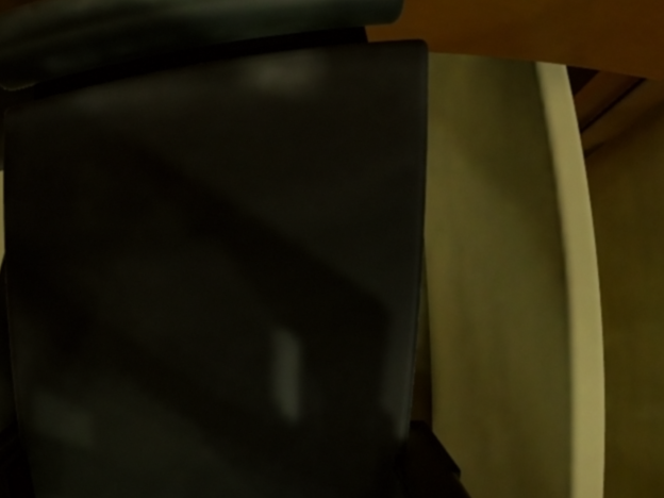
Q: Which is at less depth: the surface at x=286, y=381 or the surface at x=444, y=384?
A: The surface at x=286, y=381, I think.
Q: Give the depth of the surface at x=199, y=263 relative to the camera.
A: Its depth is about 6.0cm.
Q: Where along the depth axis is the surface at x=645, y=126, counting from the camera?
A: Looks like 24.4cm.
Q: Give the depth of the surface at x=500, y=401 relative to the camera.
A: 21.4cm, roughly.
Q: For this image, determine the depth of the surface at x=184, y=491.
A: 6.2cm.
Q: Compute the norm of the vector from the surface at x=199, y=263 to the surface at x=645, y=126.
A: My estimate is 25.2cm.
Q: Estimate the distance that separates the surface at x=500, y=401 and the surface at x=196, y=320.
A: Around 18.0cm, point to point.
